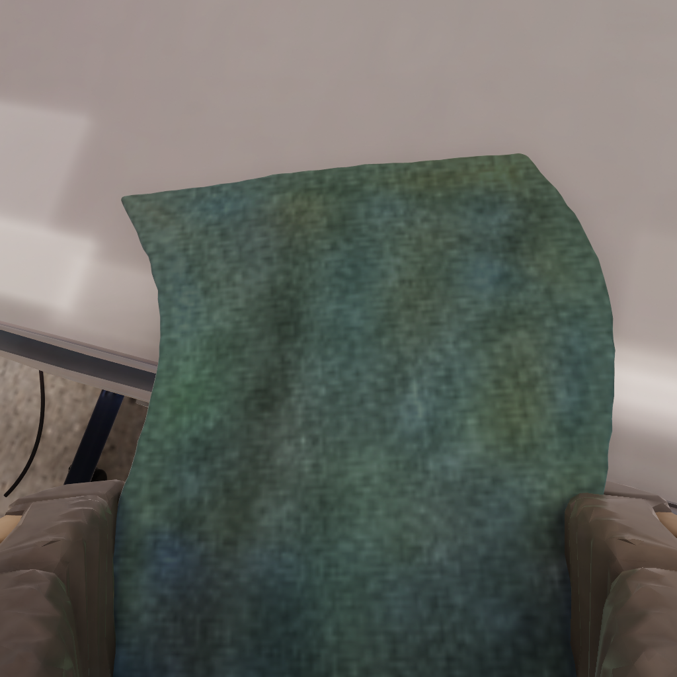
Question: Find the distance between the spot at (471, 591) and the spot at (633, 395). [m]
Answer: 0.078 meters

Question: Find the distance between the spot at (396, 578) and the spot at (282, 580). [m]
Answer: 0.015 meters

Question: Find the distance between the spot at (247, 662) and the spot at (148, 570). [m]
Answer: 0.018 meters

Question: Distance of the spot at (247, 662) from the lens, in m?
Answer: Depth: 0.088 meters.

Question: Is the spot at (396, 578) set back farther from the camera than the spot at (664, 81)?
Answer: no

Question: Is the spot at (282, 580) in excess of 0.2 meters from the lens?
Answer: no

